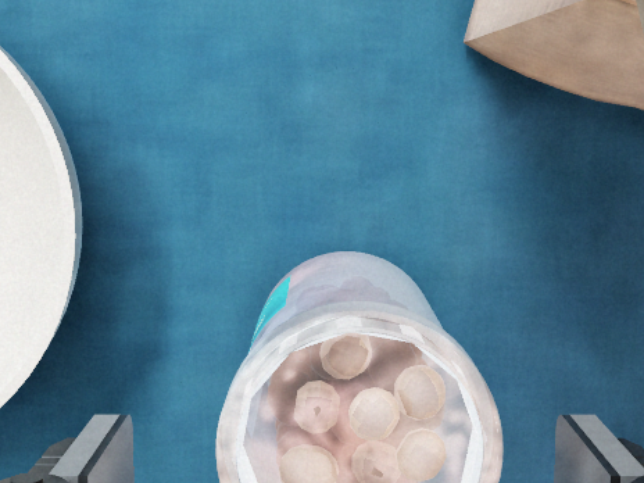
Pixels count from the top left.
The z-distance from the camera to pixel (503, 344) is 29.4 cm.
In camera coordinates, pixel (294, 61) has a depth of 28.3 cm.
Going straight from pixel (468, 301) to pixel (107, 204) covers 11.1 cm.
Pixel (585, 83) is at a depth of 25.4 cm.
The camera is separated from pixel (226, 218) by 28.9 cm.
